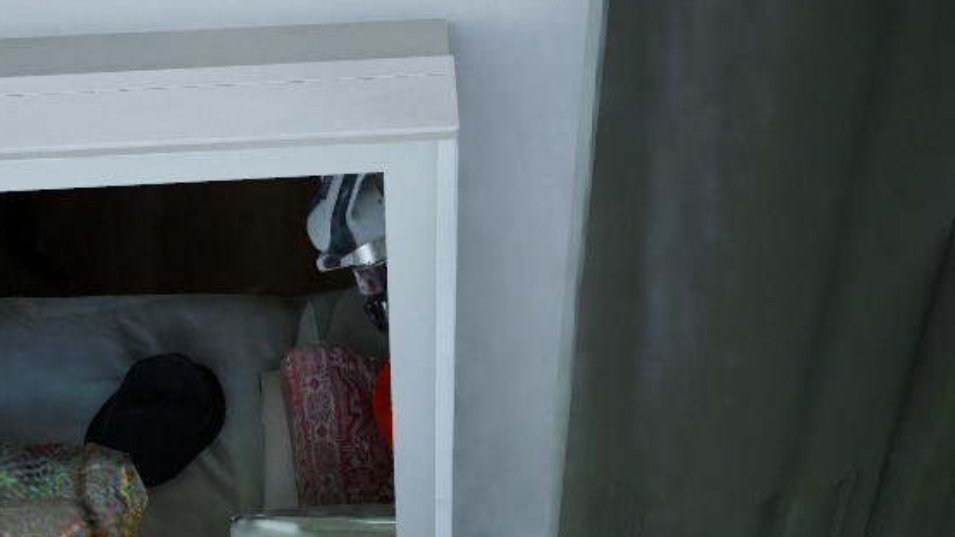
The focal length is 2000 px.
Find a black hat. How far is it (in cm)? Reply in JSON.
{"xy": [183, 407], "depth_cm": 337.0}
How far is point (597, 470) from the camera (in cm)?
245.6
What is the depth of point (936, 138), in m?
2.02
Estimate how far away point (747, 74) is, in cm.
190.2
